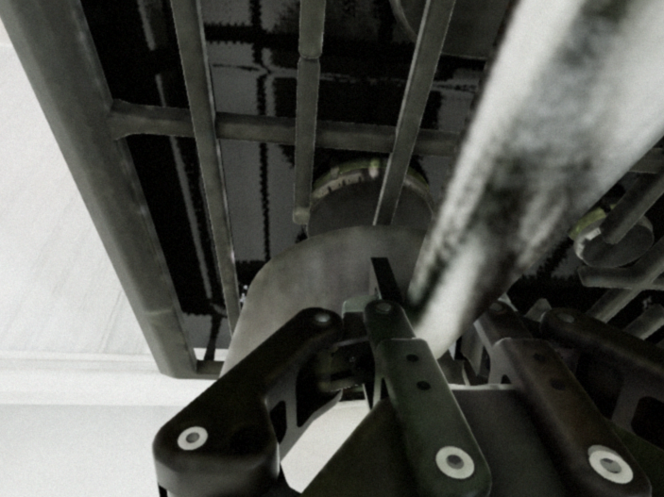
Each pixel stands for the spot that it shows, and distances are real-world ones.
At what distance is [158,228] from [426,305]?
0.872 feet

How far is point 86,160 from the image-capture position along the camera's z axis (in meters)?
0.221

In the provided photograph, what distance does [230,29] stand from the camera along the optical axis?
23.2cm

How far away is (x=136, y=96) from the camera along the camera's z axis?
0.778 feet

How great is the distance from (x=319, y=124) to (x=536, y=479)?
0.601 feet

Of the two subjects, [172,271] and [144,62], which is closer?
[144,62]

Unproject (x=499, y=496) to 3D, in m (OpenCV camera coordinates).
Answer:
(0.028, 0.041, 0.071)

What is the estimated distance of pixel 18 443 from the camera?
471 mm

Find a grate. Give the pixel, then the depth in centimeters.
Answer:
(58, 80), 18.7 centimeters

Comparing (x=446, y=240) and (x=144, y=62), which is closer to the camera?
(x=446, y=240)

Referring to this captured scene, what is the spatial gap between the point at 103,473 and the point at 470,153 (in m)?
0.545

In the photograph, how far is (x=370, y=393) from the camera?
0.401 ft

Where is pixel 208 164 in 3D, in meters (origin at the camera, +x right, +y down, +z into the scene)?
(-0.065, -0.045, 0.223)

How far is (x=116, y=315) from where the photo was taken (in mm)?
572

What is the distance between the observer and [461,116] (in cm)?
27.7

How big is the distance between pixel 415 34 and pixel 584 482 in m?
0.203

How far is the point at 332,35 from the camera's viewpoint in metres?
0.233
